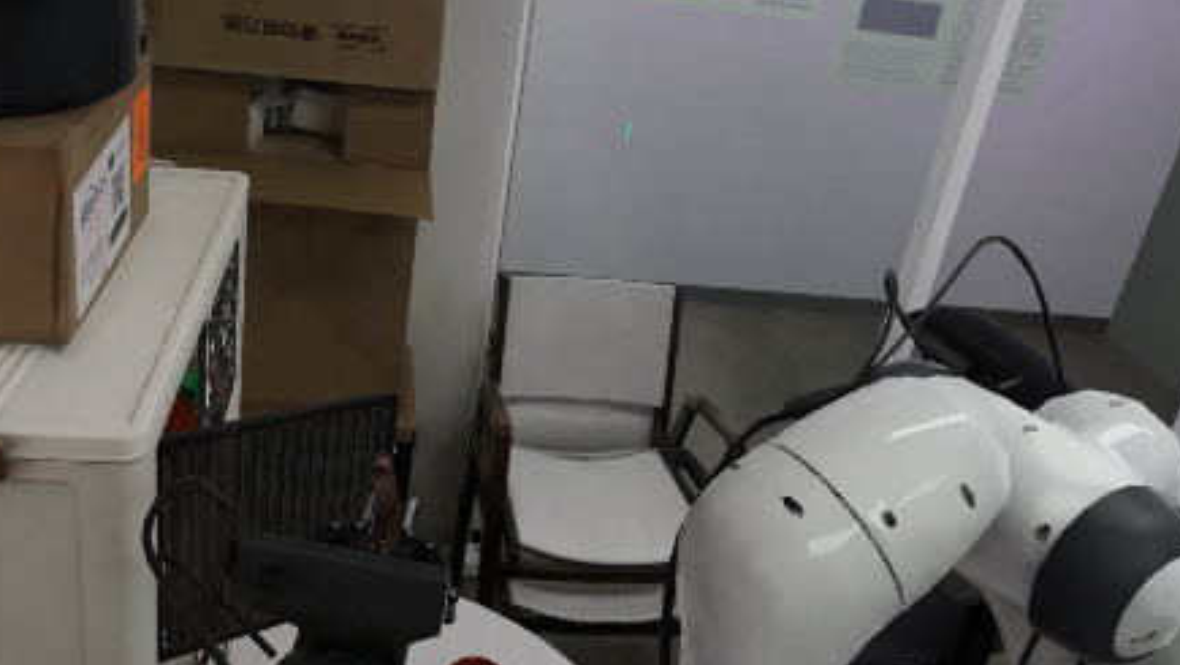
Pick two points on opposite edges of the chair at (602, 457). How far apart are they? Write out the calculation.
True span ≈ 68.4 cm
Edges: (598, 583), (609, 279)
Apparent span = √((609 - 598)² + (583 - 279)²) = 304 px
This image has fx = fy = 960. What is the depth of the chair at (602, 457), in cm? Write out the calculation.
Depth = focal length × true span / apparent span = 960 × 68.4 / 304 = 216.0 cm
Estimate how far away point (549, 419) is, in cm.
242.9
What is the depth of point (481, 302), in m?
2.32
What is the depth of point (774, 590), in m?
0.49
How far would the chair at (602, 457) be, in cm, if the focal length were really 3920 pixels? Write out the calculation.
Depth = focal length × true span / apparent span = 3920 × 68.4 / 304 = 882.0 cm
